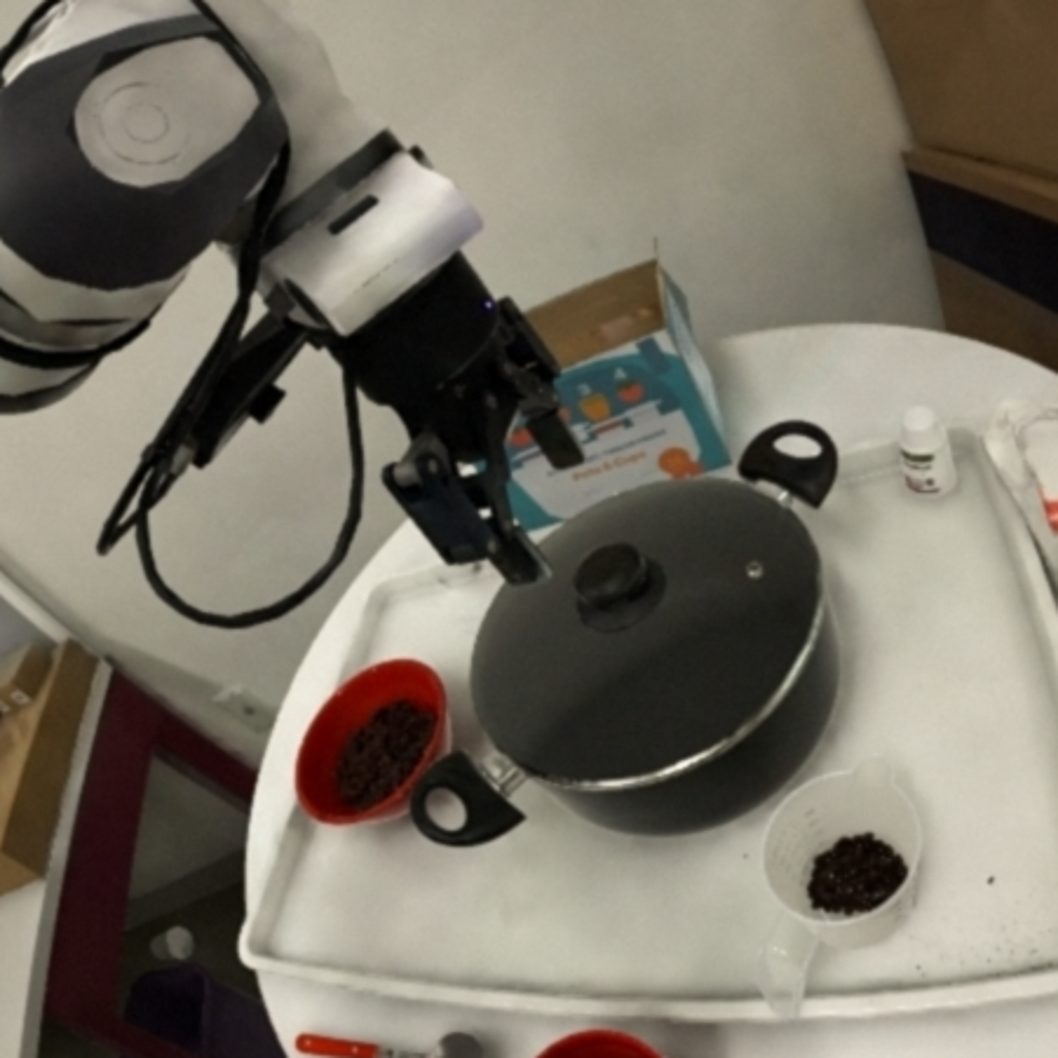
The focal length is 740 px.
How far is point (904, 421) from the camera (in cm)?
49.1
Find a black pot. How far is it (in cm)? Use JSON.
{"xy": [679, 810], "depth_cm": 40.8}
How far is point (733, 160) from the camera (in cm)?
91.7
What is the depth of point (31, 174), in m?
0.15
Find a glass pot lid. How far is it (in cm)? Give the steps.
Position in the image: (552, 688)
Edges: (476, 719), (817, 549)
Size in pixels = sqrt((817 - 476)^2 + (719 - 549)^2) = 381 px
True size ≈ 23.9 cm
Distance = focal length * true size / size in pixels = 740 * 23.9 / 381 = 46.4 cm
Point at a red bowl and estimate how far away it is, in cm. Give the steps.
Position in the image: (350, 711)
Edges: (321, 823), (428, 666)
Size in pixels = sqrt((428 - 321)^2 + (823 - 666)^2) = 190 px
True size ≈ 16.1 cm
Distance = focal length * true size / size in pixels = 740 * 16.1 / 190 = 62.7 cm
